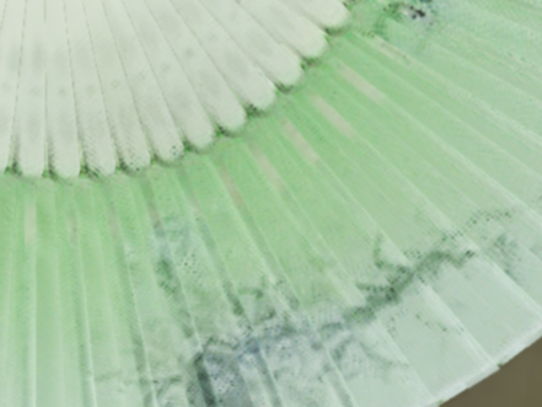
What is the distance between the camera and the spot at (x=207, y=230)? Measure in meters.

0.276 m

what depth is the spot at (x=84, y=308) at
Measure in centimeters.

28.4 cm

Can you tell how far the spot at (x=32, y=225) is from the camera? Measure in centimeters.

27.5 cm

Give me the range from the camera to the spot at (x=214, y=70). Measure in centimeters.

26.1 cm

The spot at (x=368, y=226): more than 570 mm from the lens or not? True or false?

false

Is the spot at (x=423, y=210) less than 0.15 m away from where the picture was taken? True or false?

false

